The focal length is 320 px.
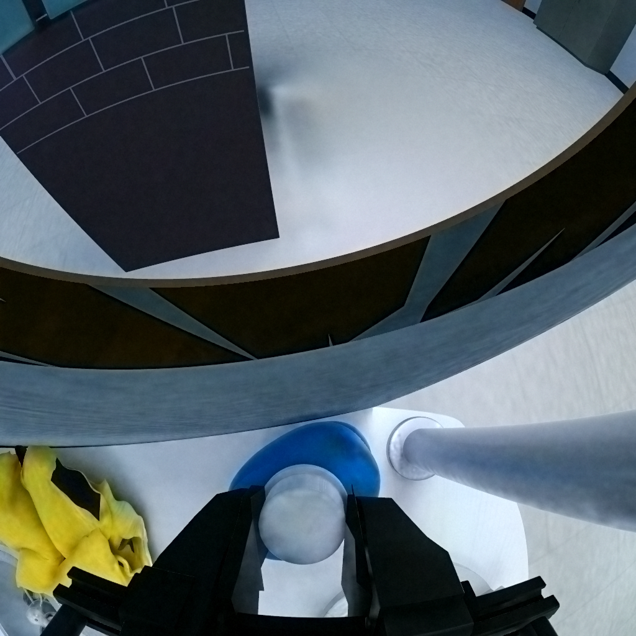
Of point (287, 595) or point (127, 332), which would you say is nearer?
point (127, 332)

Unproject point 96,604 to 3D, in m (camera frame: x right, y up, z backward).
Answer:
(-0.042, -0.054, -0.032)

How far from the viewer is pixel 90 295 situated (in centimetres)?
1.4

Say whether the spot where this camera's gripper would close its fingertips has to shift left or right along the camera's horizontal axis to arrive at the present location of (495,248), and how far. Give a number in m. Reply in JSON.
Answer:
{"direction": "right", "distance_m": 0.016}

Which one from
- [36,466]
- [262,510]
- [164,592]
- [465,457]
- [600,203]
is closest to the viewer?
[600,203]

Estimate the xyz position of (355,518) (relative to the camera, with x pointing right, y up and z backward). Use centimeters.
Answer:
(0.8, -4.4, -6.1)

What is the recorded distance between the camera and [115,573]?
0.408ft

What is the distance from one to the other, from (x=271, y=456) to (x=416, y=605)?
67 millimetres

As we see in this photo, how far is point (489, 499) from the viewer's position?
17.1cm

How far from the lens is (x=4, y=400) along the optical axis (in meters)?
0.017

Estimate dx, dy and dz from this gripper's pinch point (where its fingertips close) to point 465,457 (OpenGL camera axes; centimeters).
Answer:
(5.5, 0.6, -1.8)

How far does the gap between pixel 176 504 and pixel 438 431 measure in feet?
0.546

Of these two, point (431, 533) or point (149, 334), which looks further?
point (431, 533)

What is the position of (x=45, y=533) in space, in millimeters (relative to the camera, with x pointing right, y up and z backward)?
(-178, -141, -121)

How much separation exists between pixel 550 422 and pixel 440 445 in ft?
0.214

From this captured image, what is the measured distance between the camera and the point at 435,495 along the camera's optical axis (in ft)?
0.571

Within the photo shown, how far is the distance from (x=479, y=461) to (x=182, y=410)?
9.1 cm

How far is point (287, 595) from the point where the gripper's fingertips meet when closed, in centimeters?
14.4

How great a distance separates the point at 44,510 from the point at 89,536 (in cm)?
3.6

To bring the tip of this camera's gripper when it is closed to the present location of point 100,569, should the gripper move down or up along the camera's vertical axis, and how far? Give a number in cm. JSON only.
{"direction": "down", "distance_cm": 10.1}

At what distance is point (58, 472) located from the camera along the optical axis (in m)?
0.142

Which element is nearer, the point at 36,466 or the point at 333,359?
the point at 333,359

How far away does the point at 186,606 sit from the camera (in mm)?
34

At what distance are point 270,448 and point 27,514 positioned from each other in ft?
0.648

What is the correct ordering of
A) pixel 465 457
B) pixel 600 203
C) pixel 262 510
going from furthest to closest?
pixel 465 457 > pixel 262 510 > pixel 600 203

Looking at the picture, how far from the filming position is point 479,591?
13.9 centimetres

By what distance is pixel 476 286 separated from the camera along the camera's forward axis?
2.6 centimetres
